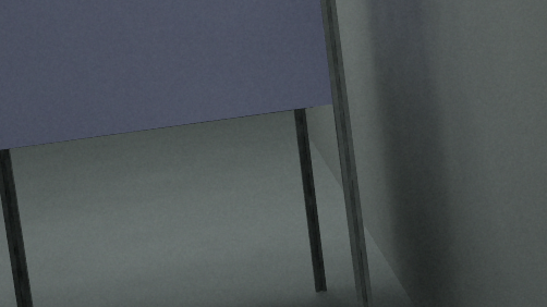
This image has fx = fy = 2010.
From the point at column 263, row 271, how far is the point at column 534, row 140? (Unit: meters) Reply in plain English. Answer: Straight-line distance, the point at column 263, row 271 to the point at column 534, row 140: 2.70 m.
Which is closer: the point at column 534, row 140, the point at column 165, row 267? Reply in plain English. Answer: In the depth comparison of the point at column 534, row 140 and the point at column 165, row 267, the closer one is the point at column 534, row 140.
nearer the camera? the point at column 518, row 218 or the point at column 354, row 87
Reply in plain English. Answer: Of the point at column 518, row 218 and the point at column 354, row 87, the shallower in depth is the point at column 518, row 218.
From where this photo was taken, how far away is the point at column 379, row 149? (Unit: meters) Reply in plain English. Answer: The point at column 379, row 149 is at a depth of 5.55 m.
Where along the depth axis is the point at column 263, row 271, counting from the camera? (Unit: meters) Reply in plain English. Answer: The z-distance from the camera to the point at column 263, row 271 is 5.85 m.
